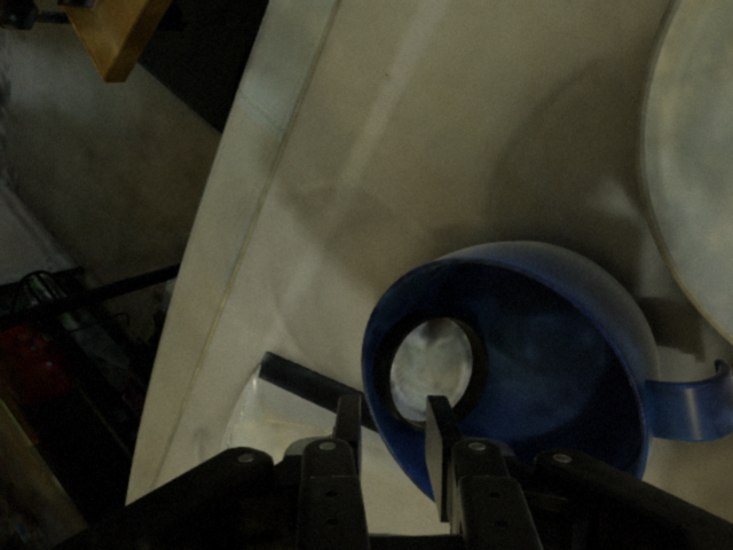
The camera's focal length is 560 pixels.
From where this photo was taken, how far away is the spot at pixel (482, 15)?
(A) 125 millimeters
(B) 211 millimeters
(B)
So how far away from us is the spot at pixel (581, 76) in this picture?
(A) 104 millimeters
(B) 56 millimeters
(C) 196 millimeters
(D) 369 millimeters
(C)
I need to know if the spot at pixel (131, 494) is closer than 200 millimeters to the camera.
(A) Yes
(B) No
(B)
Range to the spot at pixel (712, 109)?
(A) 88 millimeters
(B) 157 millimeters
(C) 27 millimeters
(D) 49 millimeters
(B)
